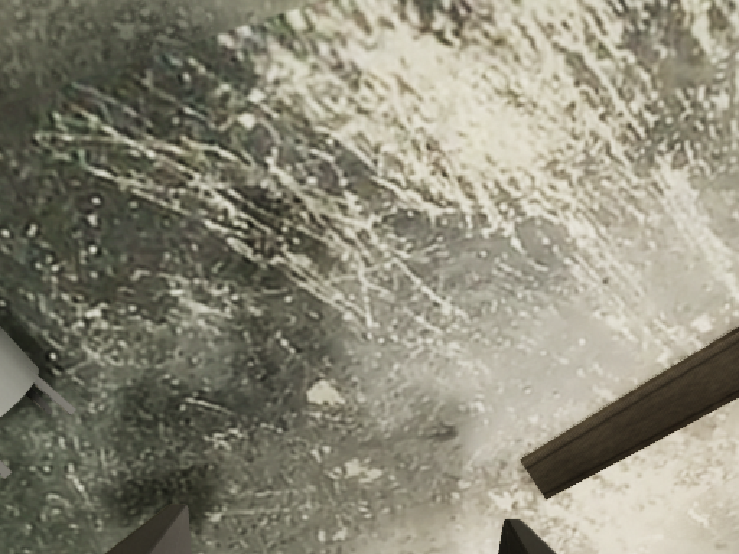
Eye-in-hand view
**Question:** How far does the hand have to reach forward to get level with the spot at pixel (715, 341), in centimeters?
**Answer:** 8.9 centimetres.

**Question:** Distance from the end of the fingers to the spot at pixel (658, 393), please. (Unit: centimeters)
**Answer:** 12.8 centimetres.

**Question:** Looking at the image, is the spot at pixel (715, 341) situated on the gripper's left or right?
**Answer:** Right.

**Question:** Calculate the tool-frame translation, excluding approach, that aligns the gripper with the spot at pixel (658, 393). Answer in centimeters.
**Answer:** Right 9.4 centimetres, down 2.4 centimetres.

